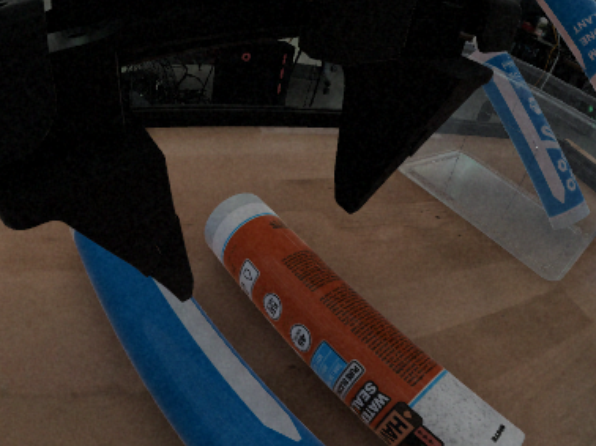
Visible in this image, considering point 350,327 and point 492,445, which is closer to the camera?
point 492,445

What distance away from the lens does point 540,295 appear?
27.5 centimetres

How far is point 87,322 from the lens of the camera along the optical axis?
205 mm

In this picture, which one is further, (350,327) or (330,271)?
(330,271)

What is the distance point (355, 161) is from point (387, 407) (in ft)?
0.356

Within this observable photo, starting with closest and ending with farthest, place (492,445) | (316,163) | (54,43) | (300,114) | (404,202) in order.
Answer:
1. (54,43)
2. (492,445)
3. (404,202)
4. (316,163)
5. (300,114)

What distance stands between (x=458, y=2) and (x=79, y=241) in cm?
23.5

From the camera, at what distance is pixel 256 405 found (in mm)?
141

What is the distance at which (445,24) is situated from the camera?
0.110 metres

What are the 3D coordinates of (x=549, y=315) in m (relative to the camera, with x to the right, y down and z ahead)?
(0.202, 0.080, 0.257)

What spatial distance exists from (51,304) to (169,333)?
113 millimetres

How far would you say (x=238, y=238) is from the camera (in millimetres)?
223

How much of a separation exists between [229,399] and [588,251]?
0.405 m

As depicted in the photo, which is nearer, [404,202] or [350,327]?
[350,327]

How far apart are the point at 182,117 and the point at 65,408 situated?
325 millimetres

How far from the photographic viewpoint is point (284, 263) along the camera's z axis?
205 mm

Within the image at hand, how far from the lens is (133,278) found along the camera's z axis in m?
0.180

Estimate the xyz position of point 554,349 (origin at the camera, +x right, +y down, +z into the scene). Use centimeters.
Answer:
(18.8, 10.0, 23.0)

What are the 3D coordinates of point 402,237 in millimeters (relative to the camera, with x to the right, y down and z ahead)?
(89, 12, 315)

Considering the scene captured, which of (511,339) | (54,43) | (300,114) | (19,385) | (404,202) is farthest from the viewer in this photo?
(300,114)

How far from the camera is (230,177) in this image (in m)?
0.346

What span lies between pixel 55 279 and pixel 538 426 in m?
0.325

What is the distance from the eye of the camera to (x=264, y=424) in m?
0.134
